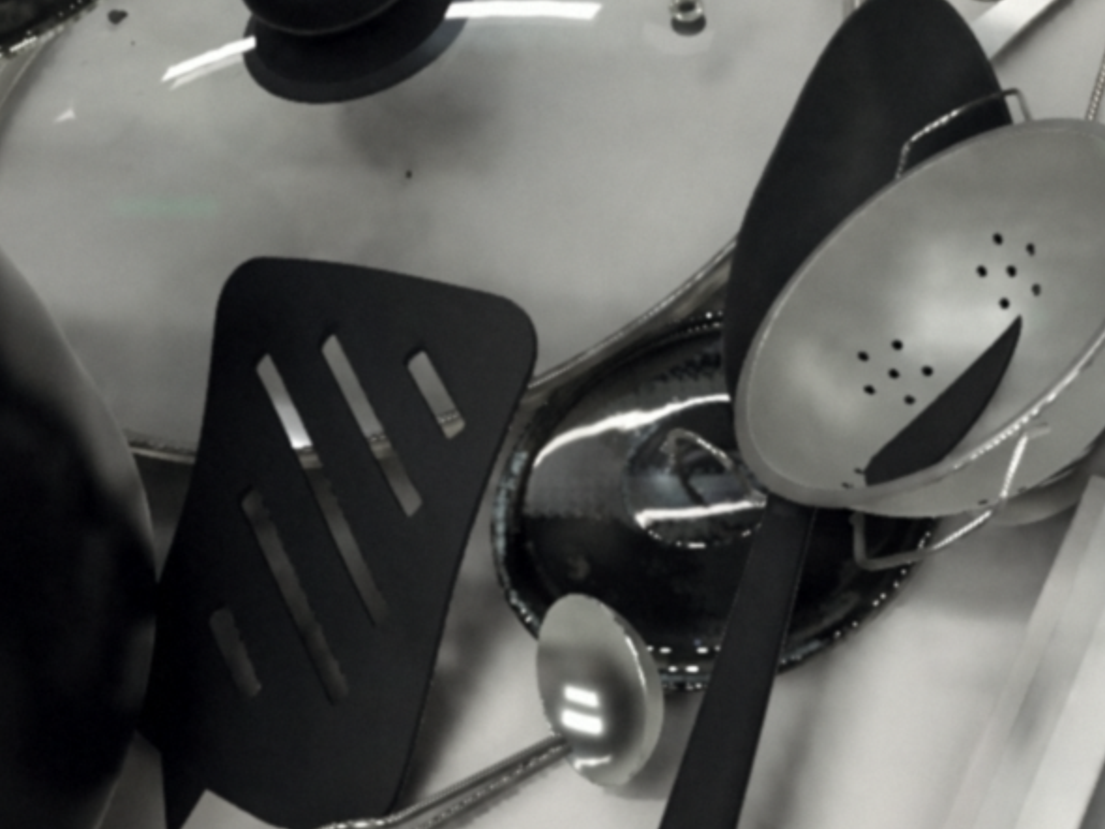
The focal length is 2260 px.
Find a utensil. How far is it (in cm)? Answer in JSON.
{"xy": [379, 319], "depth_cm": 46.5}
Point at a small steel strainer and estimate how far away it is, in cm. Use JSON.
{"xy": [993, 180], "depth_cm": 47.4}
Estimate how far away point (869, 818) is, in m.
0.420
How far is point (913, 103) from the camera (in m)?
0.503
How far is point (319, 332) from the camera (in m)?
0.471
